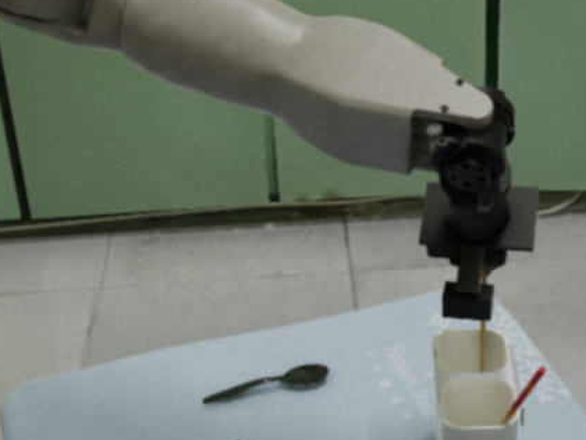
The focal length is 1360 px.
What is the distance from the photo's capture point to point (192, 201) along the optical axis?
2.727 m

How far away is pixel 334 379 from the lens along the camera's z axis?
1.492m

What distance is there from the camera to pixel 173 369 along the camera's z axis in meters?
1.527

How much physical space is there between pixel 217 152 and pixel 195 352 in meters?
1.157

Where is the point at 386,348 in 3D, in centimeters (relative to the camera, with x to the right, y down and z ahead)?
(10.5, 14.6, 153.4)

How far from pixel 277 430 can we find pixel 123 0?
495mm

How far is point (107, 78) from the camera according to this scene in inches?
101.86

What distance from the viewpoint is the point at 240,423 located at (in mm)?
1437

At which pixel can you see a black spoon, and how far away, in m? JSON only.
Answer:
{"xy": [291, 378], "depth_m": 1.492}

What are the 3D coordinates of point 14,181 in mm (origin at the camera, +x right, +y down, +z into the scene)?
(-558, -77, 2712)

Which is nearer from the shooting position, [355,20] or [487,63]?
[355,20]

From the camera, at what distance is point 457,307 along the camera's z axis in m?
1.182

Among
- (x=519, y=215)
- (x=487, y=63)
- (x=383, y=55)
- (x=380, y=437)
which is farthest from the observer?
(x=487, y=63)

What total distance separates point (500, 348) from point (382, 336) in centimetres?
23.2

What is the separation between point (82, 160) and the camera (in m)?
2.676

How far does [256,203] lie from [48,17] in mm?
1526

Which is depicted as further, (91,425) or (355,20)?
(91,425)

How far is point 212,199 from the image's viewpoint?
2726 mm
